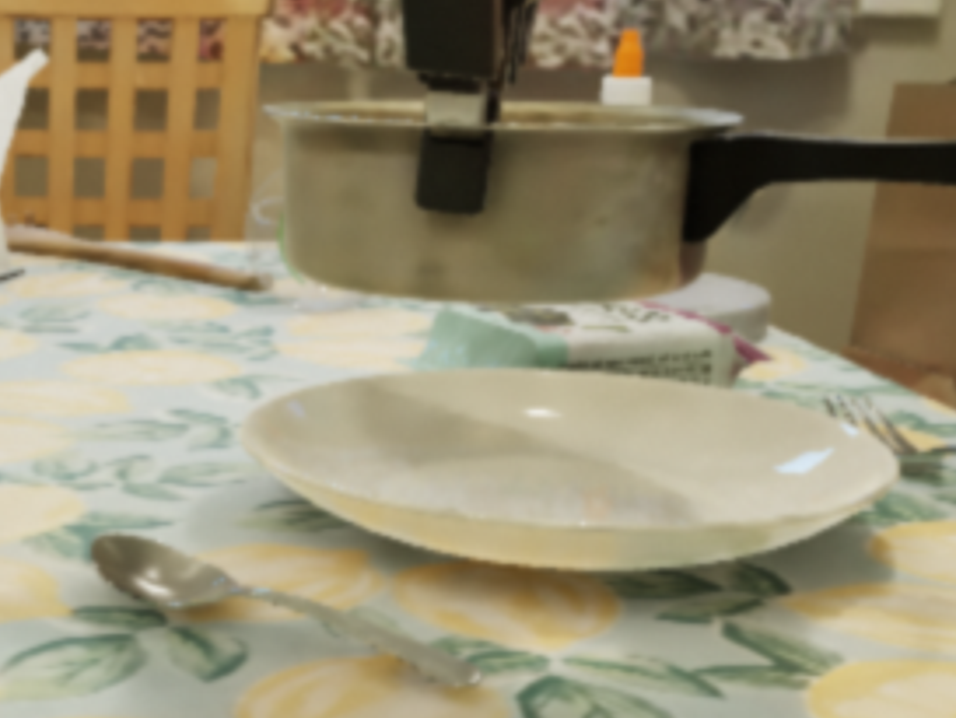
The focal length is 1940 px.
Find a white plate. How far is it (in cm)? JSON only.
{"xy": [628, 453], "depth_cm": 73.0}
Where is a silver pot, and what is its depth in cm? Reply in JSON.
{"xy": [653, 208], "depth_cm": 61.5}
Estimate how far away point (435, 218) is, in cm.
60.8
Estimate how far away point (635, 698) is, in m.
0.52
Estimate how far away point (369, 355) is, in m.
0.94
